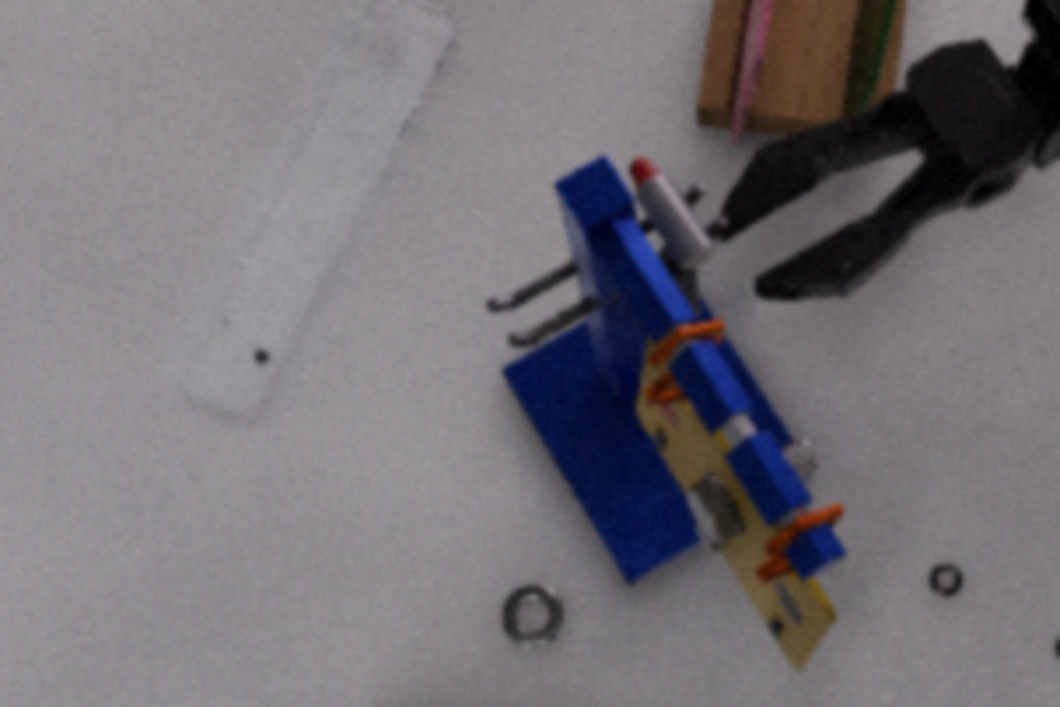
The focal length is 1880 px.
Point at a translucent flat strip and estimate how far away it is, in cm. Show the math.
Position in the image: (264, 309)
Opposite edges: (218, 409), (420, 10)
Span in pixels = √((420 − 218)² + (409 − 10)²) = 447 px
Physical span ≈ 29.6 cm
Depth = focal length × physical span ÷ span in pixels = 1880 × 29.6 ÷ 447 = 124.5 cm
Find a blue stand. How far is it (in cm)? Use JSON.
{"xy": [582, 400], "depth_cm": 114.5}
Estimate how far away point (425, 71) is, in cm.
123.7
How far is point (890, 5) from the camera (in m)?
1.097
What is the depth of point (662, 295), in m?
0.858
